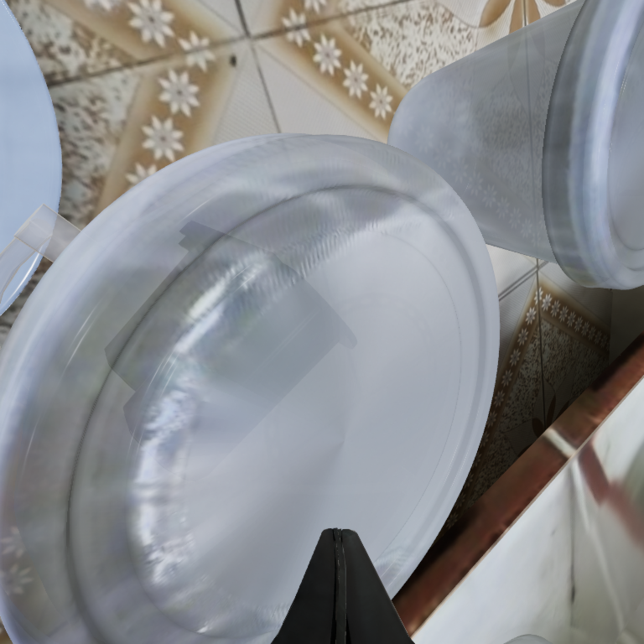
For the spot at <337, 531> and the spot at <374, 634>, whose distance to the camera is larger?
the spot at <337, 531>
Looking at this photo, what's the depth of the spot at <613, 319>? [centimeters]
around 65.2 cm
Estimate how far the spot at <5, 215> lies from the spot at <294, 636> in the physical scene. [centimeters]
around 19.5 cm
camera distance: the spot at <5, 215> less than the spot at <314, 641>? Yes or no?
no
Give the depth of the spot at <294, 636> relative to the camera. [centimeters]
around 5.6 cm
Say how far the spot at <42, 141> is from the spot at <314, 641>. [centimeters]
around 20.2 cm
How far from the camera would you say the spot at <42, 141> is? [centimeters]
around 17.5 cm
